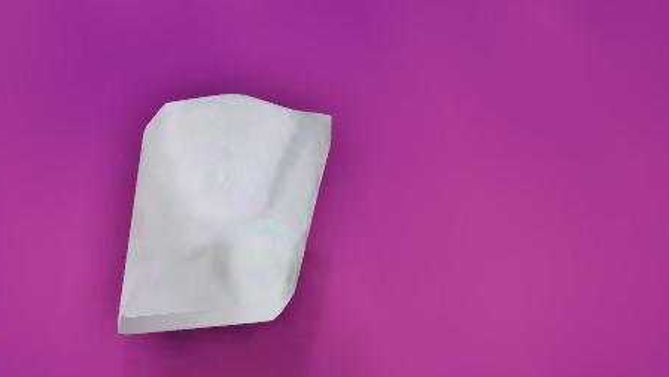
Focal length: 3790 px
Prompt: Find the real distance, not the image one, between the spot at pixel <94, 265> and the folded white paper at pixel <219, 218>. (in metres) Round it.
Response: Approximately 0.03 metres.

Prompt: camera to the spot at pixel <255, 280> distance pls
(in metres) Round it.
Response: Approximately 0.70 metres.

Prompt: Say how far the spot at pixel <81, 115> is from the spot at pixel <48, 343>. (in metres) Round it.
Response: Approximately 0.04 metres.

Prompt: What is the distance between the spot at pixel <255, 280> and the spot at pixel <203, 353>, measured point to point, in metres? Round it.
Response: Approximately 0.02 metres.

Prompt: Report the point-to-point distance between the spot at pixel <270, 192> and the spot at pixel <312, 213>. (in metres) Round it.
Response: Approximately 0.01 metres.

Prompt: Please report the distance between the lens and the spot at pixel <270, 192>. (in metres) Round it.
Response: Approximately 0.70 metres.

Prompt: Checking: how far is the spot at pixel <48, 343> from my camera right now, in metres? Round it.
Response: Approximately 0.71 metres.

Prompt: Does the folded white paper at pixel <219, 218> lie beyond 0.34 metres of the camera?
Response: Yes.

